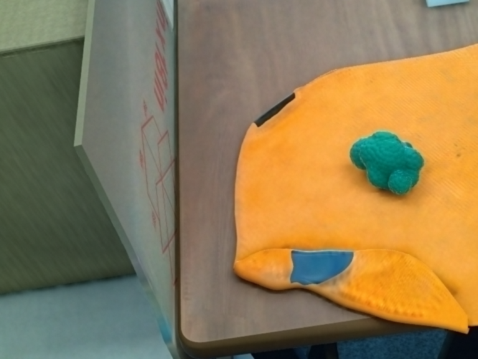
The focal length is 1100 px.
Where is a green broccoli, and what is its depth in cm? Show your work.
Position in the image: (384, 154)
Edges: (366, 137), (412, 186)
Apparent size = sqrt((412 - 366)**2 + (186 - 137)**2) = 67 px
Actual size ~ 4.8 cm
Distance from the camera = focal length * actual size / apparent size = 1100 * 4.8 / 67 = 78.8 cm
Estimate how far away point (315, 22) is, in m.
0.98
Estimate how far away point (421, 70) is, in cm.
89.9
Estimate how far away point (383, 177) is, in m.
0.79
